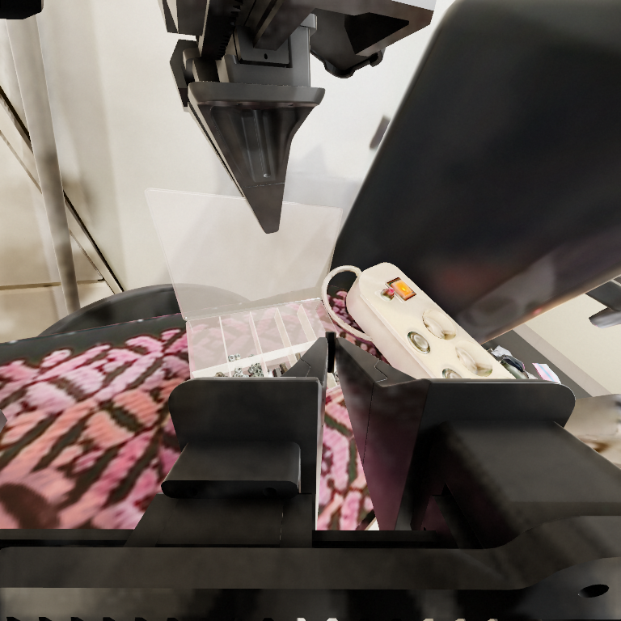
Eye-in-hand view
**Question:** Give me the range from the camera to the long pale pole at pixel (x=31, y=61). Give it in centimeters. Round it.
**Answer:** 21

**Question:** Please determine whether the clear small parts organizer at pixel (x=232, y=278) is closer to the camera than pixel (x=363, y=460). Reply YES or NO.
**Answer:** NO.

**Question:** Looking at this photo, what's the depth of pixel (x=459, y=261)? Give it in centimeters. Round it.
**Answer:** 23

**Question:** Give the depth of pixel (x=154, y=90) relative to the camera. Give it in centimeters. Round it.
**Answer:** 28

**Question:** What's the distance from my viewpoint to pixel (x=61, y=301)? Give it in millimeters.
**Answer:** 451

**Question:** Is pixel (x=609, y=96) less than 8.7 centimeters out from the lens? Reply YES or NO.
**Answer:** NO.

